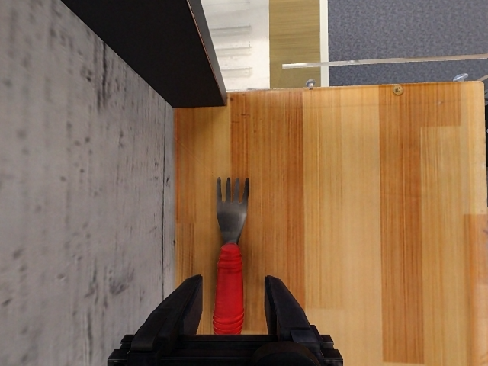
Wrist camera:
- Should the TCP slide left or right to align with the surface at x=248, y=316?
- Right
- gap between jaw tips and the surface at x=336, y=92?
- 0.174 m
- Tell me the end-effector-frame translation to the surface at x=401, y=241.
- Right: 0.132 m, up: 0.032 m, forward: 0.007 m
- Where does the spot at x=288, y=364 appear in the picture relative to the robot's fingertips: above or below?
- Below
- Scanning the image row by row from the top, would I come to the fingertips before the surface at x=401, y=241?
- No
